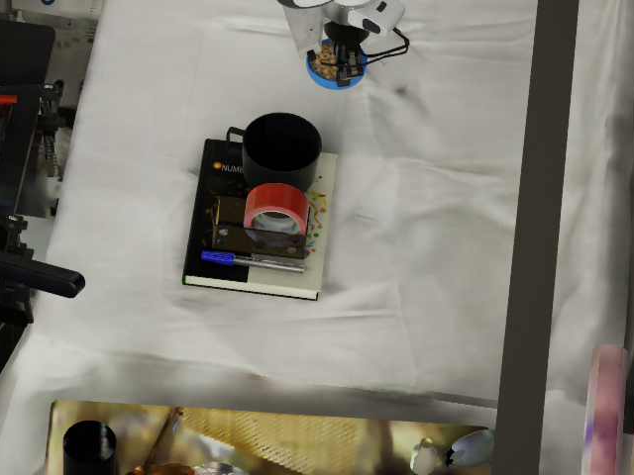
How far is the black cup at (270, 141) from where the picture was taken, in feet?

14.8

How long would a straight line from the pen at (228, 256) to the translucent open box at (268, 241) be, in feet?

0.2

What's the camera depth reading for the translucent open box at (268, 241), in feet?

14.3

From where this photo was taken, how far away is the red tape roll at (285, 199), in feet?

14.2

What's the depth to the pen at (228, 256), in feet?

14.3

